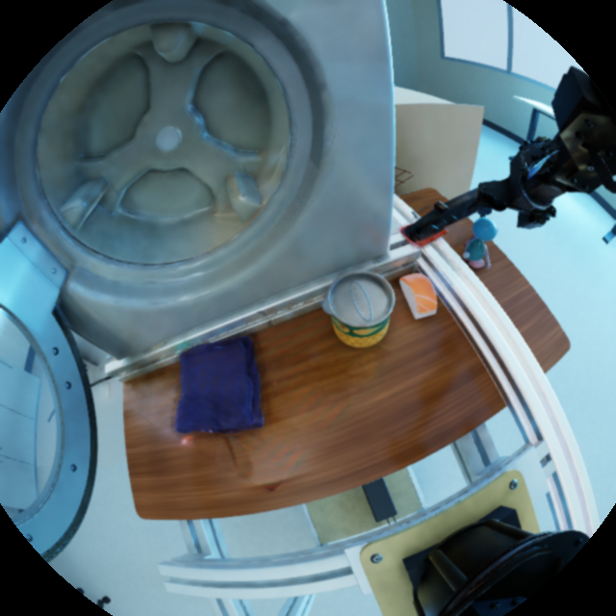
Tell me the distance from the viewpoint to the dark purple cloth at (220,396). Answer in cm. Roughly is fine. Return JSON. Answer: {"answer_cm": 25}
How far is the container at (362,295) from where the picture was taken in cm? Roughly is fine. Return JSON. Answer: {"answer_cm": 25}
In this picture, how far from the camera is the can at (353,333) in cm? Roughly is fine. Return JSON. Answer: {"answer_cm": 24}
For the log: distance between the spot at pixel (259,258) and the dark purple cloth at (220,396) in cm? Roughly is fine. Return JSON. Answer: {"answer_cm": 15}
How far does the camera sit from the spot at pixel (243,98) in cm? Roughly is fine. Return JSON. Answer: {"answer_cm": 20}
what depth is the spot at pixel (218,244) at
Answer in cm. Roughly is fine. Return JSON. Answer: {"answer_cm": 25}
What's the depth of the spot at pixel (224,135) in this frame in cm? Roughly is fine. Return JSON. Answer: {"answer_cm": 22}
